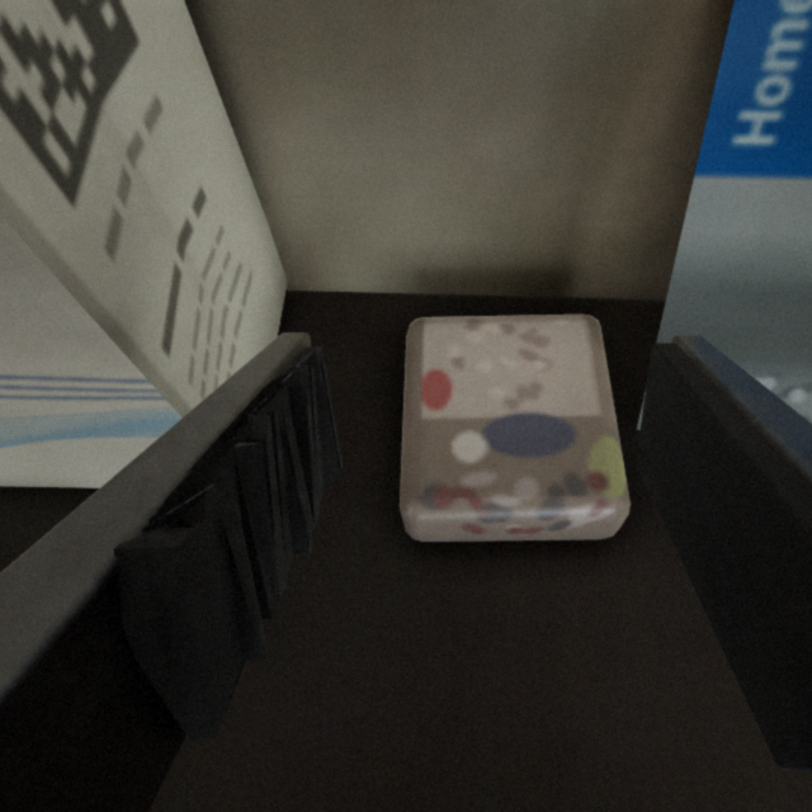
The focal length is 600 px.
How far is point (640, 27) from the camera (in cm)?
12.6
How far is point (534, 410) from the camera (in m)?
0.150
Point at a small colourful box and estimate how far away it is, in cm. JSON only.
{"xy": [477, 411], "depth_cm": 15.0}
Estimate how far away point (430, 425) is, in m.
0.148
